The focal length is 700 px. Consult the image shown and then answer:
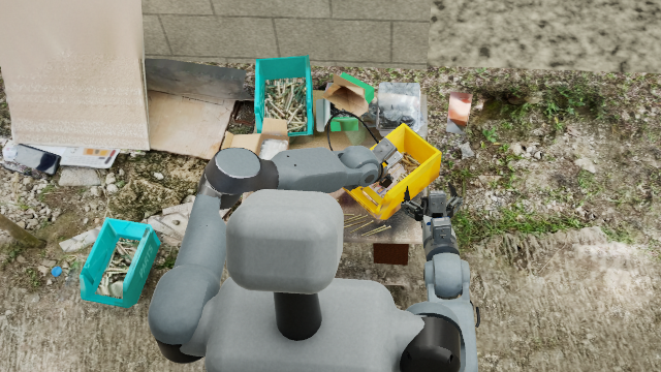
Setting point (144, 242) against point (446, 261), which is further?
point (144, 242)

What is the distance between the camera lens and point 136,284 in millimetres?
2018

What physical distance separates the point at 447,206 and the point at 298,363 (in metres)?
0.695

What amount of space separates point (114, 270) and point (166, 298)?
1.004m

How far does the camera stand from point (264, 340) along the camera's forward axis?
109.4 centimetres

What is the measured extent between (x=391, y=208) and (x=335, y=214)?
36.92 inches

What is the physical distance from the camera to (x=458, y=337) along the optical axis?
3.696ft

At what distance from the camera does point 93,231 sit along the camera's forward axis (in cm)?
217.2

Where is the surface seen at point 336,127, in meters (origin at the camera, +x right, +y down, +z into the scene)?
(0.017, -0.172, 2.046)

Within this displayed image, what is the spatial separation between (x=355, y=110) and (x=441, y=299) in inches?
28.94

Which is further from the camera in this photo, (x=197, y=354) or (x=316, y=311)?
(x=197, y=354)

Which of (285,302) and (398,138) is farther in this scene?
(398,138)

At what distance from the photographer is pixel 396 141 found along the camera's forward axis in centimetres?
193.0

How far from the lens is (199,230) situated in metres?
1.286

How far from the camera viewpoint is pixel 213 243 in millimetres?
1274

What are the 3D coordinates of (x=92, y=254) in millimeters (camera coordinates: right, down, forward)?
(-687, 198, 2008)

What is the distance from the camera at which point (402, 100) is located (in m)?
2.017
